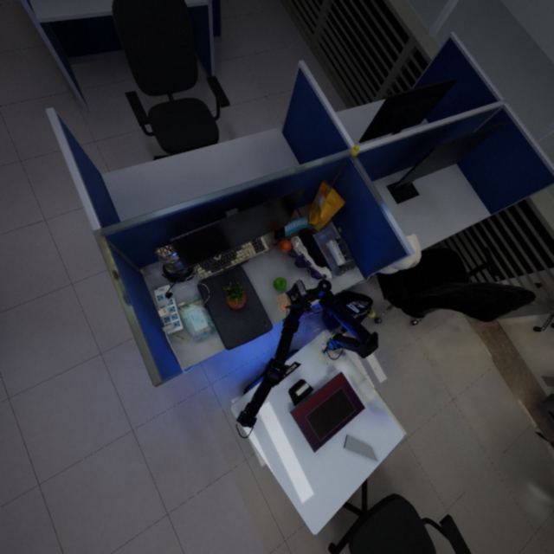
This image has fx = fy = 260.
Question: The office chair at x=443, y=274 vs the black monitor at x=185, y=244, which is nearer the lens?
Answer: black monitor

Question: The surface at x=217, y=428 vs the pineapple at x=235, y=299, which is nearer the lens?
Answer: pineapple at x=235, y=299

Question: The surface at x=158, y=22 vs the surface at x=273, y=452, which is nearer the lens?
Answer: surface at x=273, y=452

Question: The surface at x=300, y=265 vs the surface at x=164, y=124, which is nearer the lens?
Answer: surface at x=300, y=265

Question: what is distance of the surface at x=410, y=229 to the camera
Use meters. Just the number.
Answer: 1.85

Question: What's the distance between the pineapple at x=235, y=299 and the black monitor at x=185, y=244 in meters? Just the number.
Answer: 0.39

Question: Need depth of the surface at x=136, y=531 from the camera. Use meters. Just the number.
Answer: 1.71

